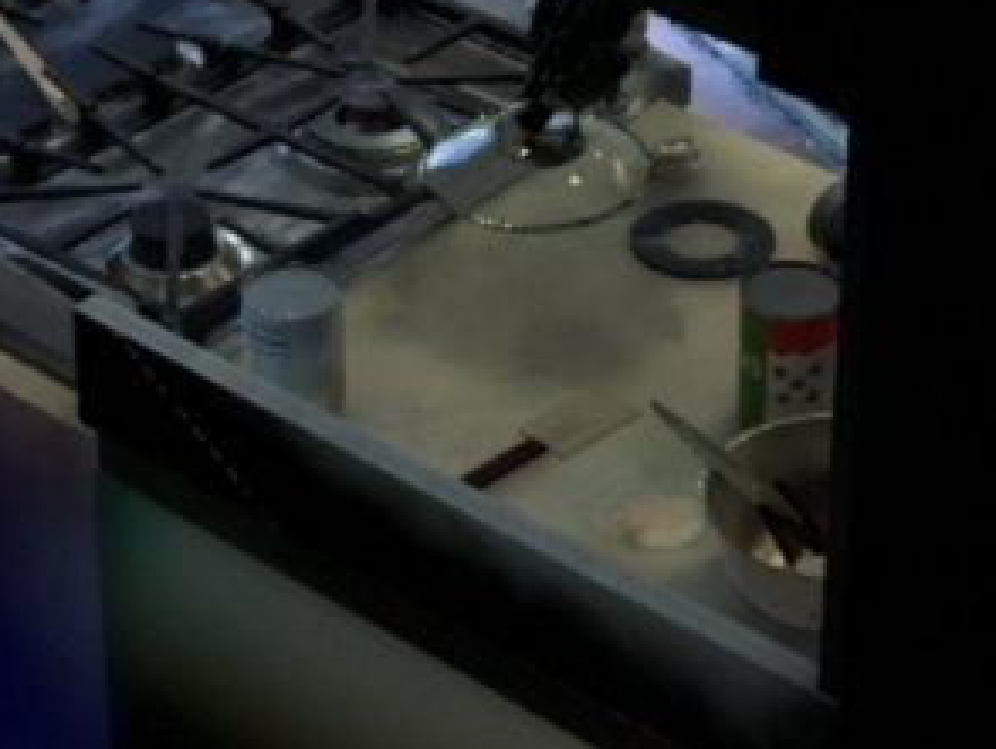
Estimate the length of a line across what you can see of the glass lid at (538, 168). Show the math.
Actual size ≈ 17.6 cm
Edges: (427, 151), (650, 185)
Apparent size = √((650 - 427)² + (185 - 151)²) = 226 px
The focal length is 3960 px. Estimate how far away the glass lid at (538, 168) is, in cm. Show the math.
Distance = focal length × actual size / apparent size = 3960 × 17.6 / 226 = 308.4 cm
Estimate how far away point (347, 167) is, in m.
3.13
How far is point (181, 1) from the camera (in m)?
3.52
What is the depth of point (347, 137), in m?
3.25
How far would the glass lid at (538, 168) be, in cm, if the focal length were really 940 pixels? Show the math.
Distance = focal length × actual size / apparent size = 940 × 17.6 / 226 = 73.2 cm
